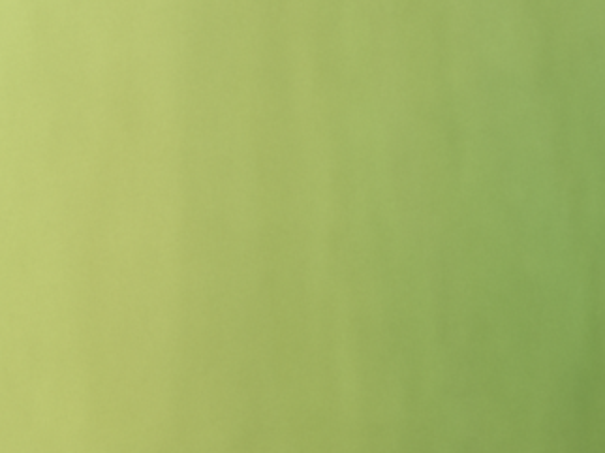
Along the viewing direction, how far away is the spot at (262, 51)?
I'd say 1.3 inches.
What is the true 3D distance from the spot at (77, 198) to the spot at (581, 29)?
0.6 inches
What's the camera depth reading for the spot at (305, 123)?
The camera is 1.3 inches from the spot at (305, 123).
Estimate how far from the lens the spot at (581, 29) is.
Roughly 1.5 inches.
what depth is the spot at (438, 341) at
About 1.5 inches.
The spot at (262, 51) is how far from the spot at (438, 341)?
About 0.4 inches.
